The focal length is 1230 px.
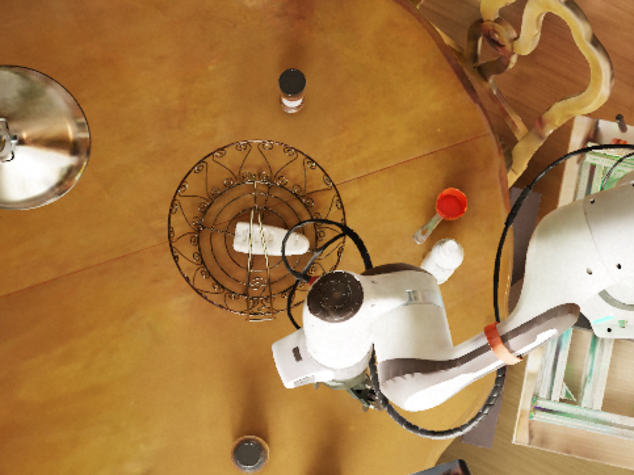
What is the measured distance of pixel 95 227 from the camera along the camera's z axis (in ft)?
7.15

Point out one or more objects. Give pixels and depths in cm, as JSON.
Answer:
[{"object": "wire basket", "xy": [265, 181], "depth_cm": 219.2}, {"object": "red measuring cup", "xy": [446, 206], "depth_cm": 220.8}, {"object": "white spray bottle", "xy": [439, 259], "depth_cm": 201.6}, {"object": "chair", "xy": [527, 144], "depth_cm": 248.2}, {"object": "floor lamp", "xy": [9, 129], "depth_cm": 156.7}]

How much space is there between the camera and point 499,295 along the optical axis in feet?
7.16

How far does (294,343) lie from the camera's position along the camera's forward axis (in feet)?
5.34

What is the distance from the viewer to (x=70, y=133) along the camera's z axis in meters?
1.64

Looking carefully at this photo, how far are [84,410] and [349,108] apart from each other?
2.349 feet

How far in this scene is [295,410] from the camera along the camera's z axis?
2132mm

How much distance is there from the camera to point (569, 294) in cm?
144.7

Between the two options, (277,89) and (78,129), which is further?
(277,89)

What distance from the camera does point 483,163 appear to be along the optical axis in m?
2.23

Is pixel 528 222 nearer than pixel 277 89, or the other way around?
pixel 277 89

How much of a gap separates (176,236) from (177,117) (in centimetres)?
22.0

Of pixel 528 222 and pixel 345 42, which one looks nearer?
pixel 345 42

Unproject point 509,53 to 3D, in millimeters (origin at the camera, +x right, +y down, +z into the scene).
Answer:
(367, -351, 2347)

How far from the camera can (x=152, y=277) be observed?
216.7 centimetres

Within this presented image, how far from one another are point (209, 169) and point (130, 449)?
512 mm

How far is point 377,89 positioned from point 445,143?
159mm

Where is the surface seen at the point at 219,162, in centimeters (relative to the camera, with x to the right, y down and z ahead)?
(-17.5, -13.6, 221.1)
